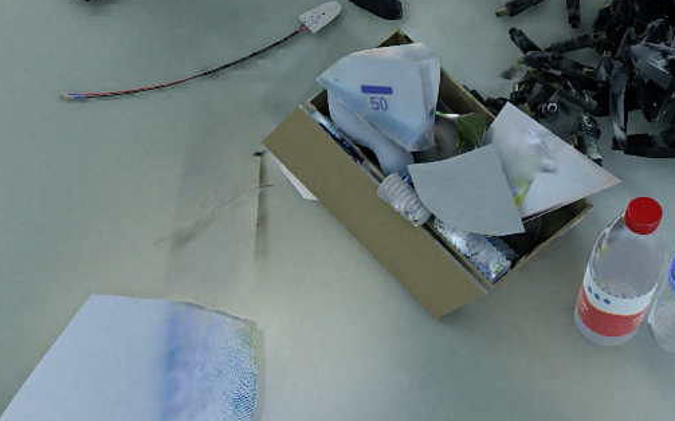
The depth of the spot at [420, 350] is 1.30 m.
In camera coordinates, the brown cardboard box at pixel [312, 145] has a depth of 1.37 m.
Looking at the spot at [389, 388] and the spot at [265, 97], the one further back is the spot at [265, 97].
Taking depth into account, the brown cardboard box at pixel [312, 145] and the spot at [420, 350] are 0.25 m apart.
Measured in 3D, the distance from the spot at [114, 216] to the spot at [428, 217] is 0.35 m.
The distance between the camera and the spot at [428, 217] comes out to 1.34 m.
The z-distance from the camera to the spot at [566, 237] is 1.36 m.
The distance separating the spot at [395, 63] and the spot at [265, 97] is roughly 0.20 m.
